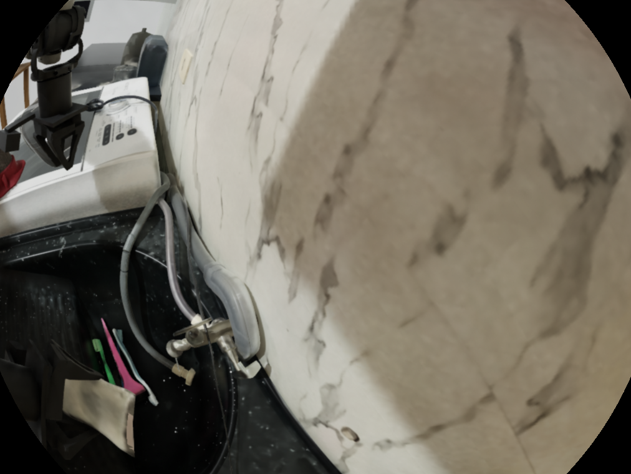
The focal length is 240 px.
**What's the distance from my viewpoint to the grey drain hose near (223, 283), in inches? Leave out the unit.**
11.5

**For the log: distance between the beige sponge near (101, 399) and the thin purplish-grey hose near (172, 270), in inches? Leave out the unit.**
9.5

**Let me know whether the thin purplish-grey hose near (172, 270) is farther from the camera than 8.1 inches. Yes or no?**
Yes

